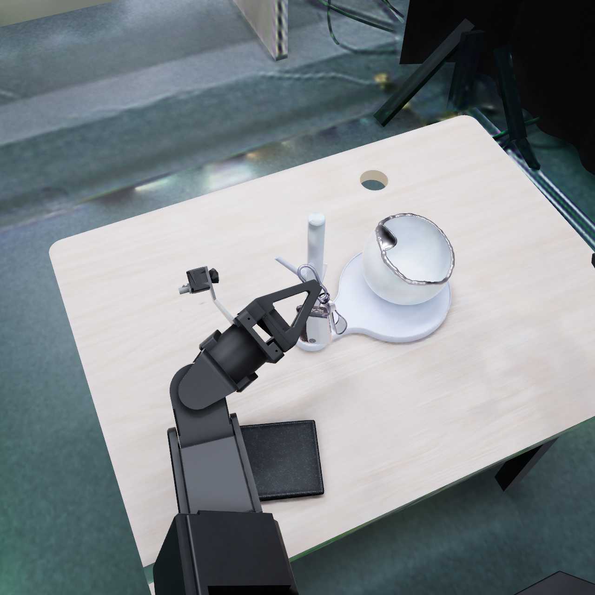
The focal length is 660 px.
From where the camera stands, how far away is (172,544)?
56.6 cm

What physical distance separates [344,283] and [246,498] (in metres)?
0.443

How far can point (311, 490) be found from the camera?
81.7 centimetres

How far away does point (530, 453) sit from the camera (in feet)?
4.142

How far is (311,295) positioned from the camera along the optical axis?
749mm

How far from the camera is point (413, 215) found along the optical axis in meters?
0.961

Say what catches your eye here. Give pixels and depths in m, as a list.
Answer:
- white bowl (401, 252): 1.007 m
- key fob keychain (325, 320): 0.780 m

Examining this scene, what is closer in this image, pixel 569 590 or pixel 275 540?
pixel 275 540

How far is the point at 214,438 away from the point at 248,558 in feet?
0.538

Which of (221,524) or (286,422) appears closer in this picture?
(221,524)

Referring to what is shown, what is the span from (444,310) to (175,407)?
0.451m

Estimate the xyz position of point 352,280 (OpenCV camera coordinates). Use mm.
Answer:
(83, -27, 998)

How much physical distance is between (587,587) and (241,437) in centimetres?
74.4

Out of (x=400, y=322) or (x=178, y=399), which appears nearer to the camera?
(x=178, y=399)

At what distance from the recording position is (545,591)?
1.082 m

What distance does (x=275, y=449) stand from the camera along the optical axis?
0.844 meters

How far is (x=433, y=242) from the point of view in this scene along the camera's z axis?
3.244 ft

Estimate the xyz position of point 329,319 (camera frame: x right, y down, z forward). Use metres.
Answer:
(0.040, 0.027, 0.811)
